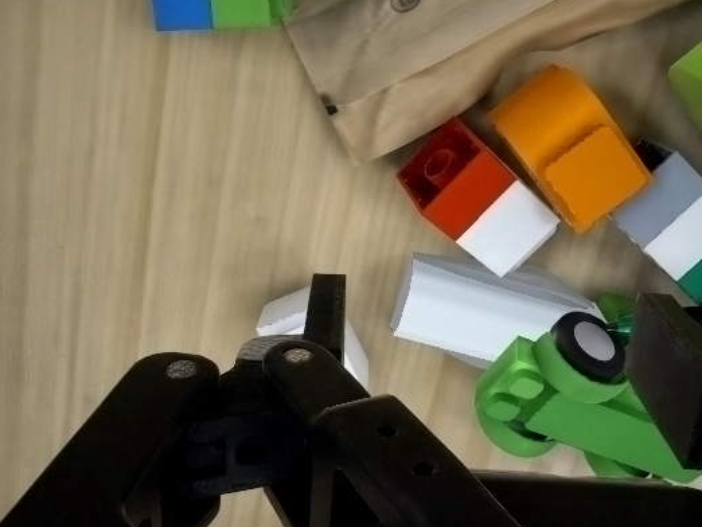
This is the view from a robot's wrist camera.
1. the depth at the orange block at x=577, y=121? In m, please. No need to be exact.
Approximately 0.24 m.
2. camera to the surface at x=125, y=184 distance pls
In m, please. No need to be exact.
Approximately 0.29 m.
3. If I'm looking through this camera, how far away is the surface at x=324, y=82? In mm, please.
Approximately 267 mm.
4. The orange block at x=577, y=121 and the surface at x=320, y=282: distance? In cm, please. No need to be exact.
Approximately 13 cm.
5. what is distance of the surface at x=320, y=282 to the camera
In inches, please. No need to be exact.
Approximately 6 in.
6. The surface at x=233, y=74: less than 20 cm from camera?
No.
